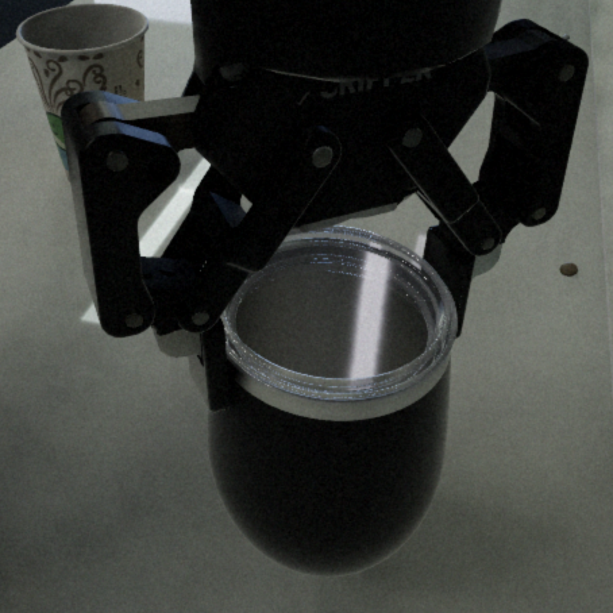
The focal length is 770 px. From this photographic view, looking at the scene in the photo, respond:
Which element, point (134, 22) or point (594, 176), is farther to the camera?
point (594, 176)

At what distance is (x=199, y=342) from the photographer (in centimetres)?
22.5

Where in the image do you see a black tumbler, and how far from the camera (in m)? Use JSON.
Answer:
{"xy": [268, 442], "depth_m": 0.240}

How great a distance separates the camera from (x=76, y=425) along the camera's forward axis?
400 millimetres

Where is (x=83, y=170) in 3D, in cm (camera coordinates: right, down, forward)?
(-5.0, -3.0, 17.0)

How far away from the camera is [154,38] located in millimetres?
802

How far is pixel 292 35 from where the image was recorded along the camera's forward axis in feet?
0.508

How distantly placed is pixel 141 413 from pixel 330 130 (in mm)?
256

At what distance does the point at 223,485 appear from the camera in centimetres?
27.3

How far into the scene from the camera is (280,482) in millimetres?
248

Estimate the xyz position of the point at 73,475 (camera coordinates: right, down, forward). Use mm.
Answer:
(-113, 82, 377)

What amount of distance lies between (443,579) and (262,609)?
3.11 inches

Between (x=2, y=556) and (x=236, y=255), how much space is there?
22.3 cm

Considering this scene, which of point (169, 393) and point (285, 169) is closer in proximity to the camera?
point (285, 169)

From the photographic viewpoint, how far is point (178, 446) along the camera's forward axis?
392 millimetres

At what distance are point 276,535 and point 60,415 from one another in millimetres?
184

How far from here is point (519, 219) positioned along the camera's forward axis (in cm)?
24.3

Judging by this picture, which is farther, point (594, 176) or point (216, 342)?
point (594, 176)
